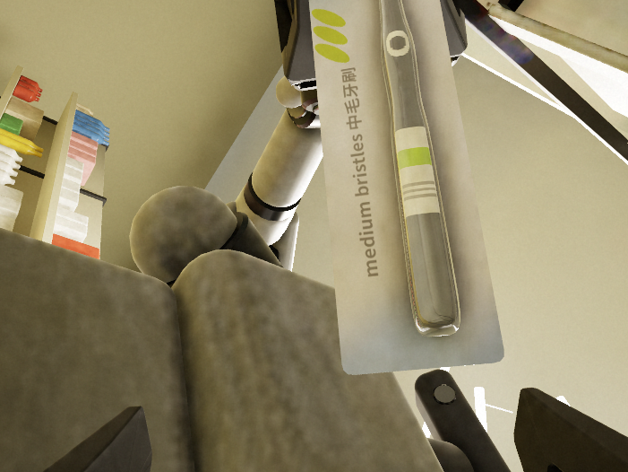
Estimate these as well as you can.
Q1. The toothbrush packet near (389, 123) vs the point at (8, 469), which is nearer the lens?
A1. point at (8, 469)

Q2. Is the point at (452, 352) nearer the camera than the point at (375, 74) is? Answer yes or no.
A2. Yes

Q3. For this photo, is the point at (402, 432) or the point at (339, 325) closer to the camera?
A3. point at (339, 325)

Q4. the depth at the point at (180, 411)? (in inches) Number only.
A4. 9.0

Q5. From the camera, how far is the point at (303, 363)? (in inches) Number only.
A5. 10.0

